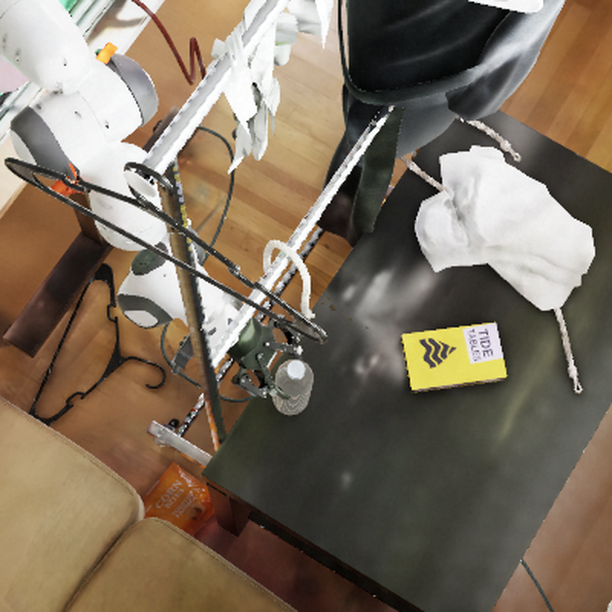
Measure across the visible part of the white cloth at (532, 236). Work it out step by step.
Real size ≈ 31.7 cm
Opposite edges: (433, 197), (591, 260)
Size in the image = √((591 - 433)² + (260 - 197)²) = 170 px
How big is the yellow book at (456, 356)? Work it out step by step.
Real size ≈ 17.7 cm
Opposite edges: (405, 363), (501, 351)
Size in the image = √((501 - 405)² + (363 - 351)²) = 97 px
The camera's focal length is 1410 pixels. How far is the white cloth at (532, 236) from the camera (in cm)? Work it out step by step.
Depth = focal length · real size / size in the image = 1410 · 31.7 / 170 = 262.9 cm
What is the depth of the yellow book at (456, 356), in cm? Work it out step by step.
Depth = focal length · real size / size in the image = 1410 · 17.7 / 97 = 257.3 cm
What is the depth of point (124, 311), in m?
2.285
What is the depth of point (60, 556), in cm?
240.9
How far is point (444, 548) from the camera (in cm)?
246.7
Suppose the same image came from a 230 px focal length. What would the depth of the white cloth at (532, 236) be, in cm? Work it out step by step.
Depth = focal length · real size / size in the image = 230 · 31.7 / 170 = 42.9 cm
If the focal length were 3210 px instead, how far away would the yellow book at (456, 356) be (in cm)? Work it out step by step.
Depth = focal length · real size / size in the image = 3210 · 17.7 / 97 = 585.7 cm
